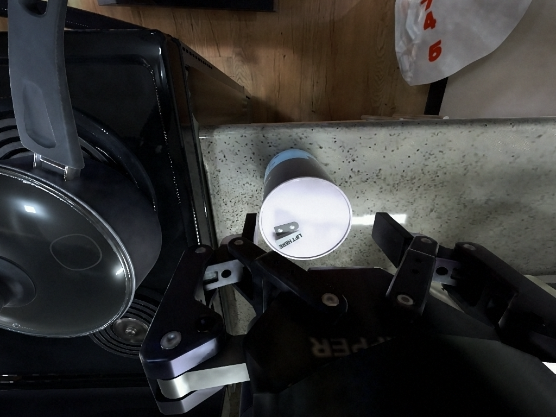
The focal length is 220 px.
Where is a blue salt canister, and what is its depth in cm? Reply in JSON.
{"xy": [296, 225], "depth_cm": 20.4}
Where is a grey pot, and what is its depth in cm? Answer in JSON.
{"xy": [63, 159], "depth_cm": 17.5}
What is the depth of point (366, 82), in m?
1.036
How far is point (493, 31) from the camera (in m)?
0.648
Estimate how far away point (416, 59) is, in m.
0.859
